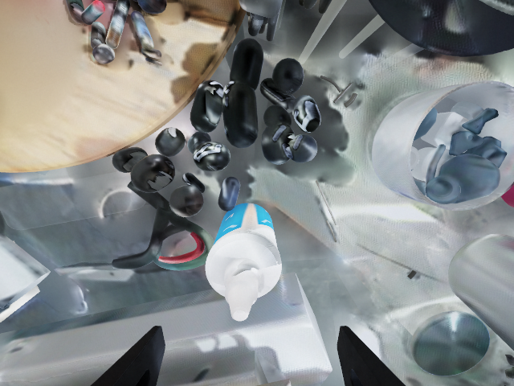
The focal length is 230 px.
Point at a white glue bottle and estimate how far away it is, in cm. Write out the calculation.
Position in the image: (230, 248)
Edges: (209, 250), (278, 250)
Size in the image = 278 − 209 = 69 px
Real size ≈ 4.1 cm
Distance from the camera = focal length × real size ÷ size in the image = 230 × 4.1 ÷ 69 = 13.7 cm
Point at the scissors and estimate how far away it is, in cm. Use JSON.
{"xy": [195, 257], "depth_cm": 20.2}
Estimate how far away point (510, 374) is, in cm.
23.9
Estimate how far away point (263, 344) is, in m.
0.172
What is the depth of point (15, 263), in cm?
19.1
